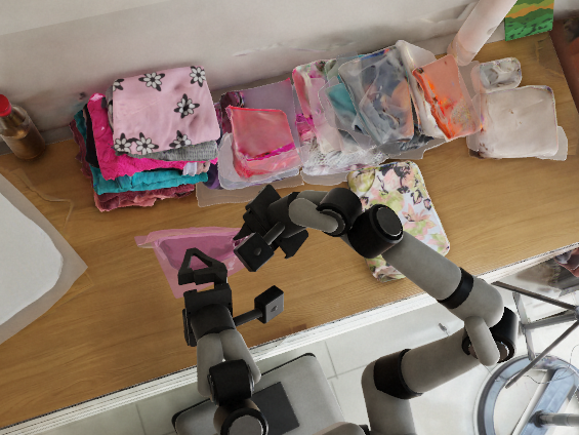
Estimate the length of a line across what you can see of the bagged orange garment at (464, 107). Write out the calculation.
True size: about 17.8 cm
Endpoints: (440, 58), (479, 138)
Size in pixels = sqrt((479 - 440)^2 + (138 - 58)^2) = 89 px
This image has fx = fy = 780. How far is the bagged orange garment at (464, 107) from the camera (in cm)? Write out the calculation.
Distance = focal length * true size / size in pixels = 780 * 17.8 / 89 = 156.0 cm
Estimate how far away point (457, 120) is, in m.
1.579
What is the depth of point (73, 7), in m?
1.096
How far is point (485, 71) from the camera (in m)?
1.643
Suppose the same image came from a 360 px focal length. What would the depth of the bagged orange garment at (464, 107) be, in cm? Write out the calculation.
Distance = focal length * true size / size in pixels = 360 * 17.8 / 89 = 72.0 cm
